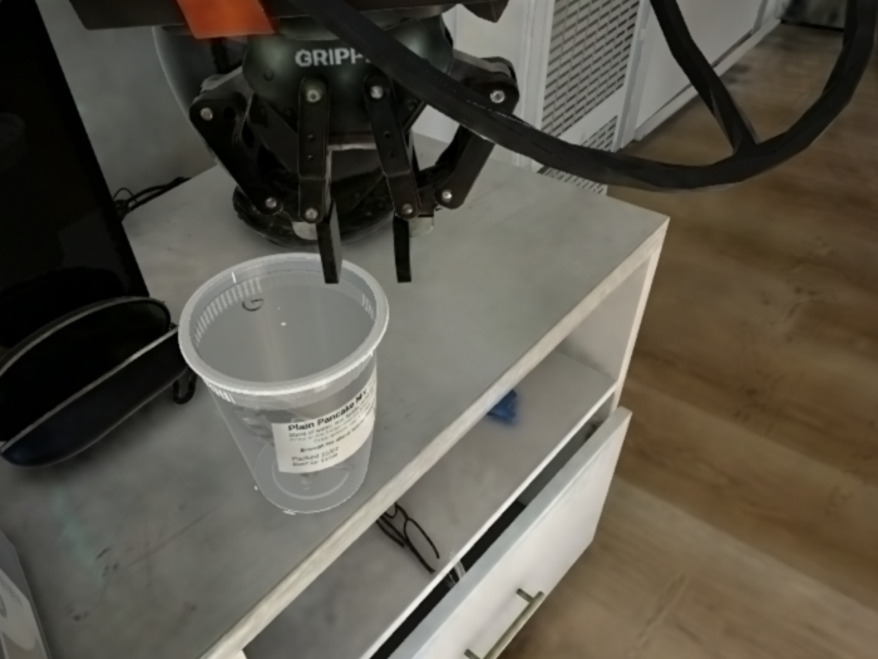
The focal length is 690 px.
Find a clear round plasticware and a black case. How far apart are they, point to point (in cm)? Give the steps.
Clear round plasticware: pixel (314, 320), depth ≈ 38.8 cm
Black case: pixel (25, 402), depth ≈ 52.2 cm
Difference in the image plane ≈ 22.9 cm
Depth difference = 52.2 - 38.8 = 13.4 cm
Distance = √(difference in the image plane² + depth difference²) = √(22.9² + 13.4²) = 26.5 cm
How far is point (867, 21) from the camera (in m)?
0.16
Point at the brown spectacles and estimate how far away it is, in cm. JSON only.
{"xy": [429, 557], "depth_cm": 63.8}
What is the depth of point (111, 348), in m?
0.56
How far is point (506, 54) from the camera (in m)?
1.11
